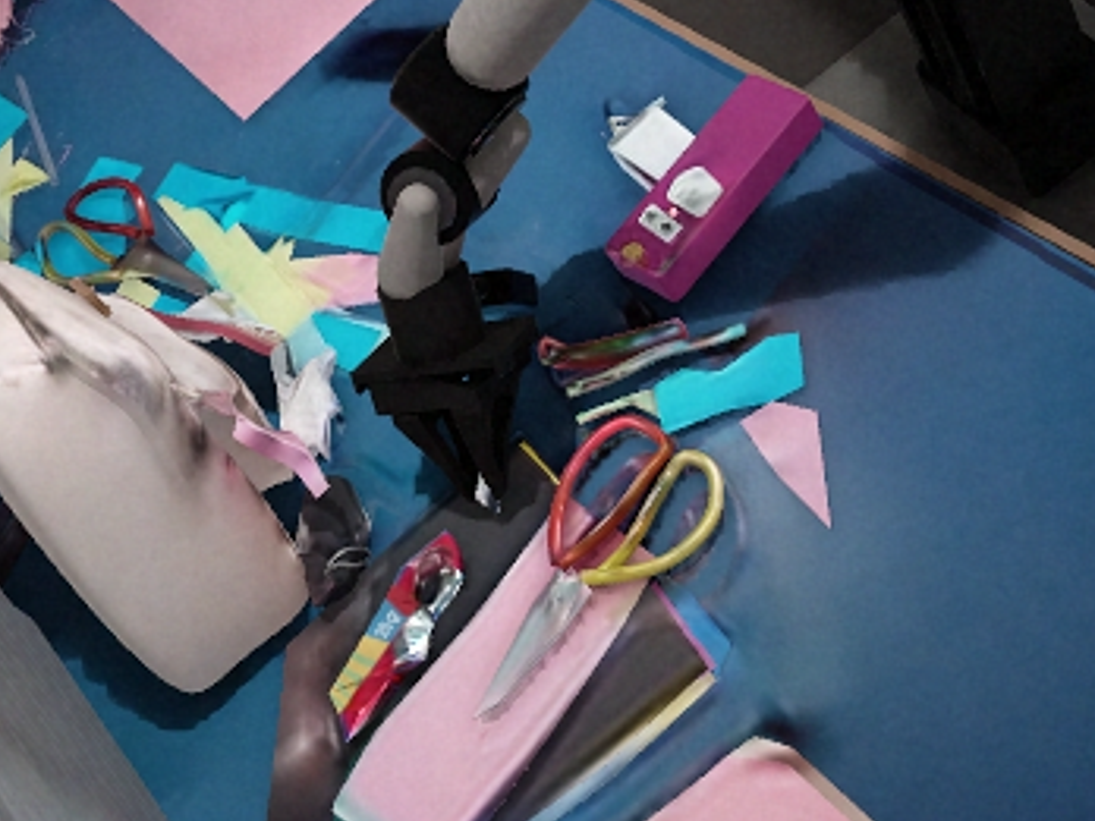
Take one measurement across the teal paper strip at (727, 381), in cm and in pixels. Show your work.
Actual size ≈ 9.1 cm
Edge pixels: (657, 403), (801, 360)
Size in the image = √((801 − 657)² + (403 − 360)²) = 150 px
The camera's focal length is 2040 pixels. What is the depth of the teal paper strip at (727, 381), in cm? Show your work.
Depth = focal length × actual size / size in the image = 2040 × 9.1 / 150 = 123.8 cm
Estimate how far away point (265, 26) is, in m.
1.64
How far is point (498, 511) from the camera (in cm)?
124.1
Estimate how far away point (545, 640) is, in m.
1.18
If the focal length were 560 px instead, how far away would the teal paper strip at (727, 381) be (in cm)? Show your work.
Depth = focal length × actual size / size in the image = 560 × 9.1 / 150 = 34.0 cm
